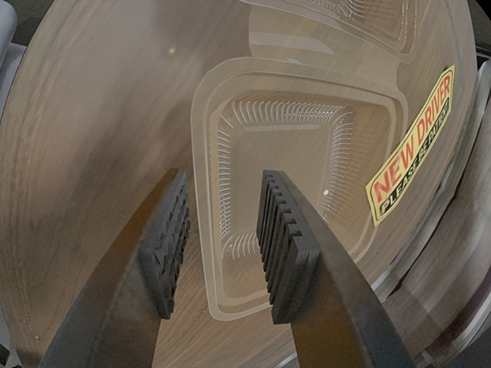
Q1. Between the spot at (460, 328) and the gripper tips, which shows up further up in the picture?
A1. the gripper tips

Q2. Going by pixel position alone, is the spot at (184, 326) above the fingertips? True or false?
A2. false

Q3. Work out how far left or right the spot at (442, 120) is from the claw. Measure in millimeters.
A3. right by 339

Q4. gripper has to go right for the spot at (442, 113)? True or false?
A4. true

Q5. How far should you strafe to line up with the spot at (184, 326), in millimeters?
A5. left by 43

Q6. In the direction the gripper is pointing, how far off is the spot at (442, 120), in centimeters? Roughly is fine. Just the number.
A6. 17

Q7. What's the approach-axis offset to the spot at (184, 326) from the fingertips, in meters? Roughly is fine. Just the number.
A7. 0.05

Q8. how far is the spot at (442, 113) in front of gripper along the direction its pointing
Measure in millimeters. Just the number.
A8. 170

